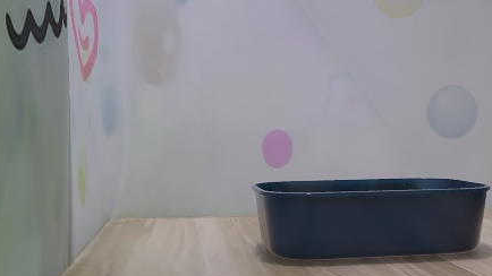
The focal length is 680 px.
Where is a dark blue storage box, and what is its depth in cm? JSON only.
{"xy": [355, 221], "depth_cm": 64.6}
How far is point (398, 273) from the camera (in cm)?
59.5
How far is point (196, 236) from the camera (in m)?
0.818
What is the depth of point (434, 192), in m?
0.651
